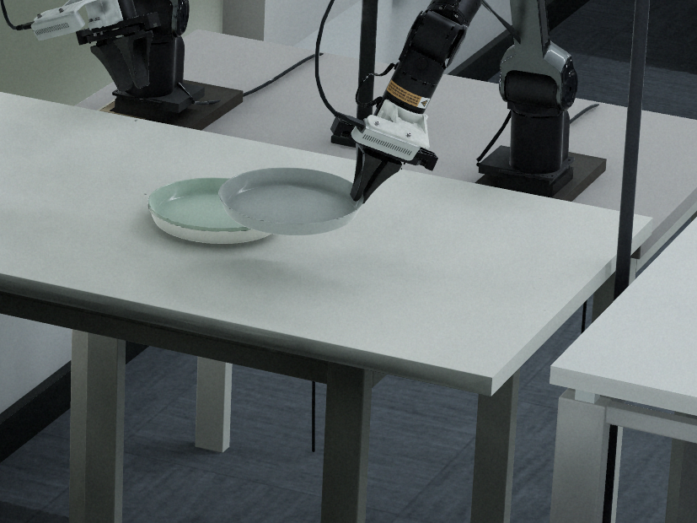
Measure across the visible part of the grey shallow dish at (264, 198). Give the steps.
True size ≈ 18.1 cm
Edges: (220, 201), (363, 201)
Apparent size = 363 - 220 = 143 px
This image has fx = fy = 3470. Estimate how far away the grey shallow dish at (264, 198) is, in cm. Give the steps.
Depth = focal length * true size / apparent size = 3470 * 18.1 / 143 = 439.2 cm
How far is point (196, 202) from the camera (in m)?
4.61
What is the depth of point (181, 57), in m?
5.02
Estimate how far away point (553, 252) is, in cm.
453.2
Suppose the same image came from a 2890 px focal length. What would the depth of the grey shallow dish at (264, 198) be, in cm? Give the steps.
Depth = focal length * true size / apparent size = 2890 * 18.1 / 143 = 365.8 cm
